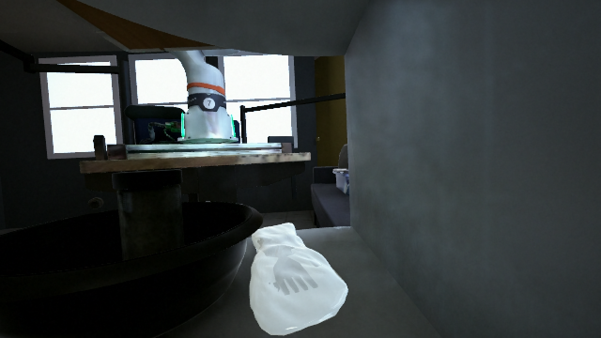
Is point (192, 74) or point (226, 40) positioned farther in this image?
point (192, 74)

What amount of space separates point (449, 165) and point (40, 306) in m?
0.193

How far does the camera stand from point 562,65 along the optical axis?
0.202 feet

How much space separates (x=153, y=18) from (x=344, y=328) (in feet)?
0.987

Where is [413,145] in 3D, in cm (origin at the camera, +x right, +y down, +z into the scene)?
(7.0, -1.5, 14.2)

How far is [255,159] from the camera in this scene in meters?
0.716

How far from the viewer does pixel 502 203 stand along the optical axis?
8.1 centimetres

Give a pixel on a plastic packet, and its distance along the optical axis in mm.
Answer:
(284, 286), 154 mm

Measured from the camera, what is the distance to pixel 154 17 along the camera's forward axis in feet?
0.719

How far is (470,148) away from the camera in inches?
3.75

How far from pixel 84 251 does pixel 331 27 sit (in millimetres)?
321

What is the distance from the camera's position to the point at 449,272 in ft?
0.371

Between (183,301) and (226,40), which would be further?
(226,40)

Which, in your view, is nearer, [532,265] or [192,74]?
[532,265]

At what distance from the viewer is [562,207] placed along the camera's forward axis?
0.063 metres

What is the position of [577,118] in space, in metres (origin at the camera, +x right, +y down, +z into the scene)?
(0.070, -0.013, 0.059)

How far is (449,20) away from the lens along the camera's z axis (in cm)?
10.5

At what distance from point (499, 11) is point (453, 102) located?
0.115ft
